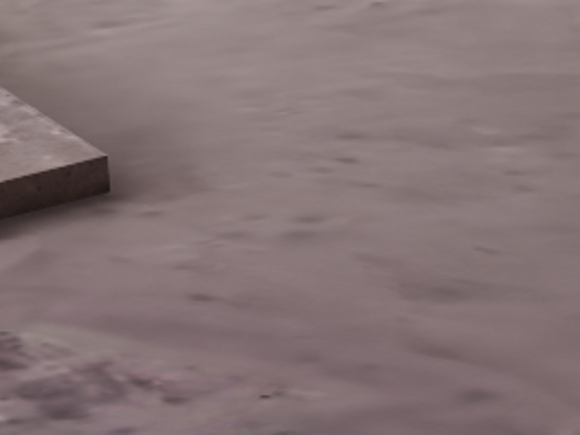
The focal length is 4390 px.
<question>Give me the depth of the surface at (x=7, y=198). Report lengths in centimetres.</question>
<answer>about 169 centimetres</answer>
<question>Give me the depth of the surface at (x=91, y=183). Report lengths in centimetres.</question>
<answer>about 171 centimetres</answer>
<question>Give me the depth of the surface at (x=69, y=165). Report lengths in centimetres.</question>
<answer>about 170 centimetres</answer>
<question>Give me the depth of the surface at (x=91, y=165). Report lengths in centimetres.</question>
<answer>about 171 centimetres</answer>
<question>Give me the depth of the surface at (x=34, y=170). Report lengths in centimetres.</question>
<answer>about 170 centimetres</answer>
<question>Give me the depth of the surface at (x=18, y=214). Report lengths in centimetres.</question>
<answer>about 170 centimetres</answer>
